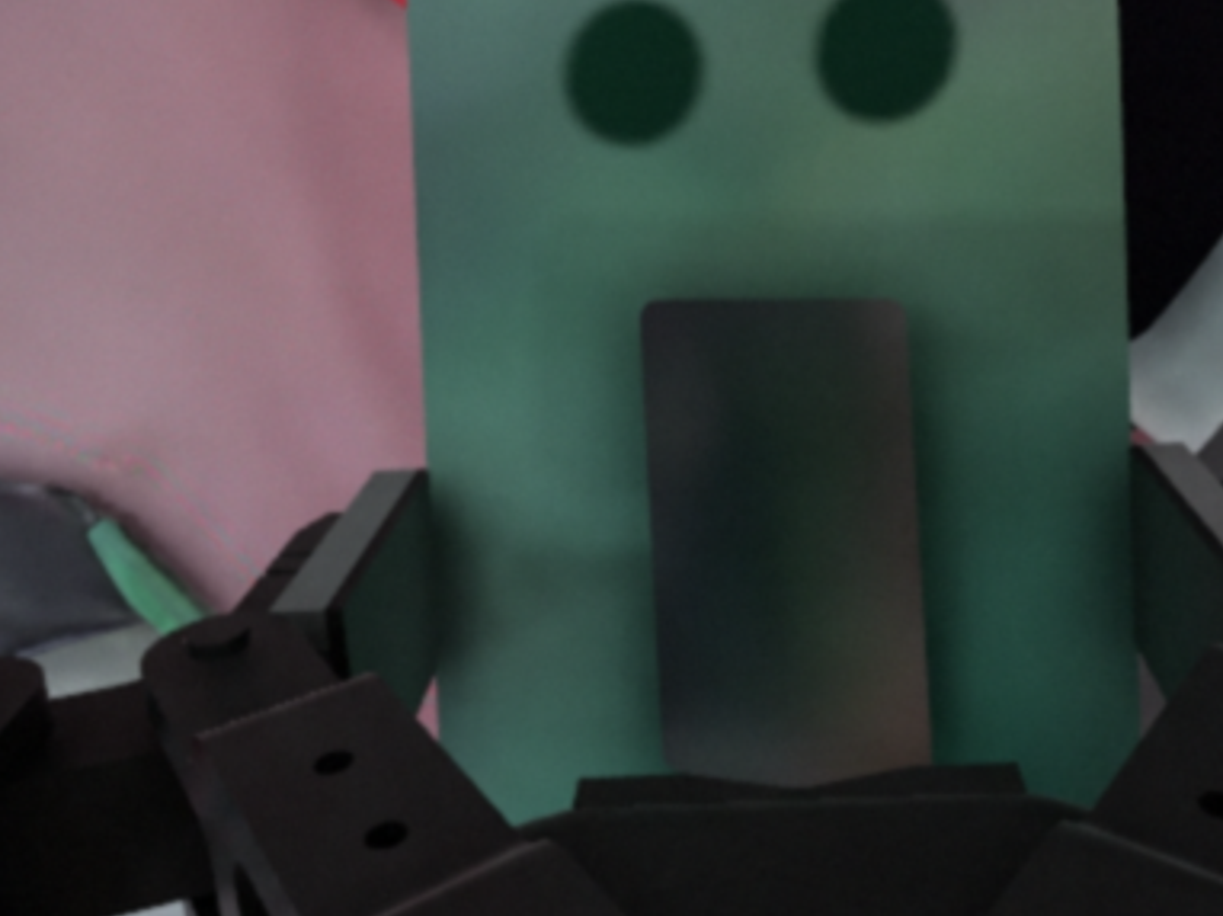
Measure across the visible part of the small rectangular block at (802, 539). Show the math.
Physical span ≈ 3.0 cm
Endpoints: (650, 547), (918, 533)
Span in pixels = √((918 - 650)² + (547 - 533)²) = 268 px
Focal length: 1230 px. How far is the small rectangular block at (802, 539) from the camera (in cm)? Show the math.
Depth = focal length · physical span / span in pixels = 1230 · 3.0 / 268 = 13.8 cm
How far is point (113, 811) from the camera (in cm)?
9.6
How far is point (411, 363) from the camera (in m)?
0.341
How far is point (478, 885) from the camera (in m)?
0.063
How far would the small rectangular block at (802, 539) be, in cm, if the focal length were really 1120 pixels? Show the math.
Depth = focal length · physical span / span in pixels = 1120 · 3.0 / 268 = 12.5 cm
